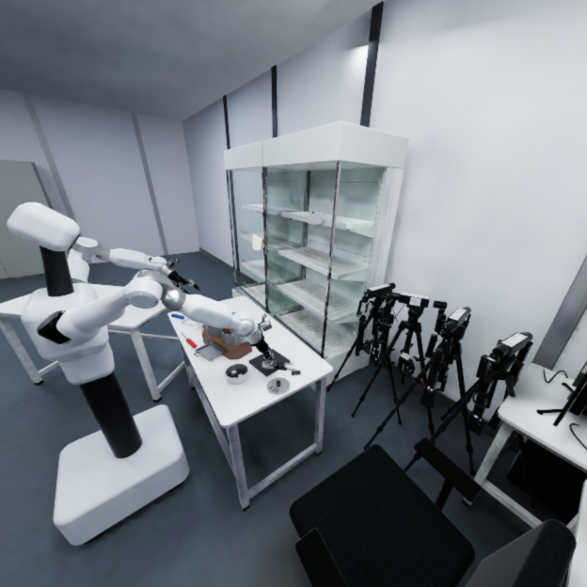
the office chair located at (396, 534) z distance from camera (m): 0.81
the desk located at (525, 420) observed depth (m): 0.93
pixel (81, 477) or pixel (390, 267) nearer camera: pixel (81, 477)
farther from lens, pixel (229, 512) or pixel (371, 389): pixel (371, 389)
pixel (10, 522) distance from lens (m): 1.37
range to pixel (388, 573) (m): 0.73
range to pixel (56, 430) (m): 1.88
